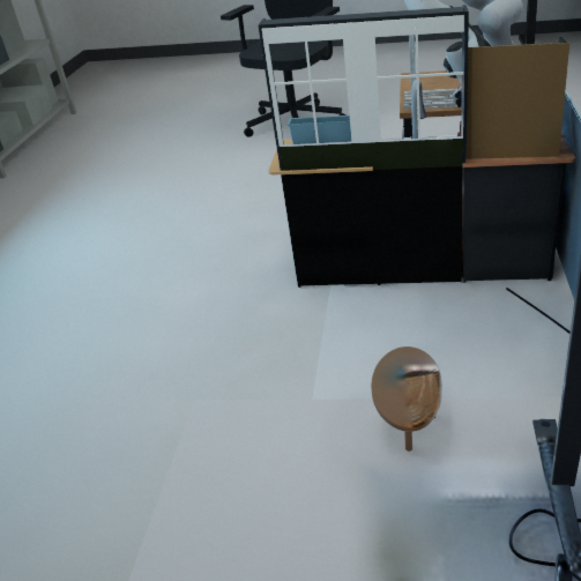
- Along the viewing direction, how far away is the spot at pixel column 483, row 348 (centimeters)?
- 230 cm from the camera.
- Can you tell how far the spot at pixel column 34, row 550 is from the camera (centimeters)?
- Its depth is about 192 cm.
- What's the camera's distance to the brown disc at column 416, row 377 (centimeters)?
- Approximately 196 cm.
